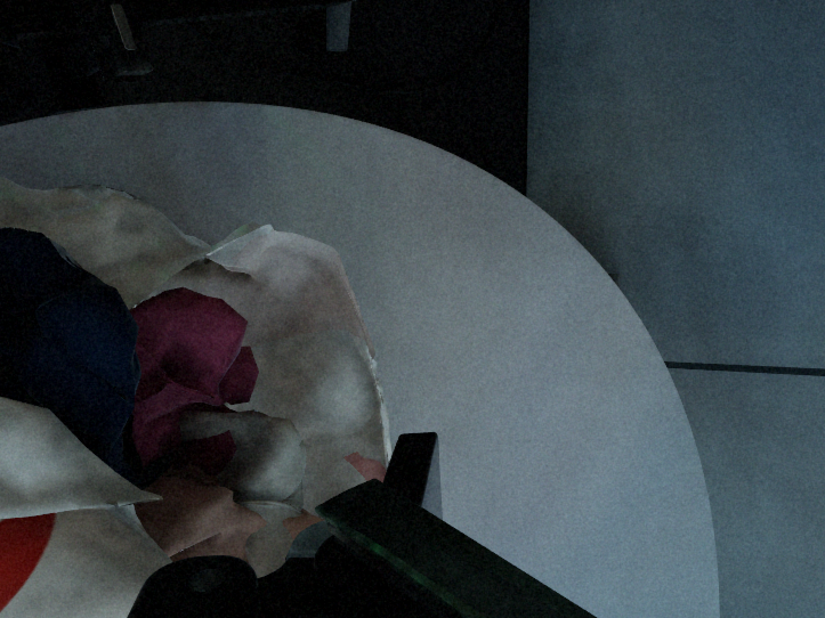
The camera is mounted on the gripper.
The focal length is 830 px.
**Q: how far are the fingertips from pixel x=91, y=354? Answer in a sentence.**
I'd put it at 8 inches.

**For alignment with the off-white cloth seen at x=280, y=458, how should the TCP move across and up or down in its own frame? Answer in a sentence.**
The alignment correction needed for the off-white cloth seen at x=280, y=458 in the gripper's own frame is 5 inches to the left and 4 inches down.

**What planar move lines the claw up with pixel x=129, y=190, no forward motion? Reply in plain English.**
Needs 9 inches to the left and 0 inches up to point at pixel x=129, y=190.

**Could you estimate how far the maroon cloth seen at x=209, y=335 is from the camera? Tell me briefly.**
Roughly 14 inches.

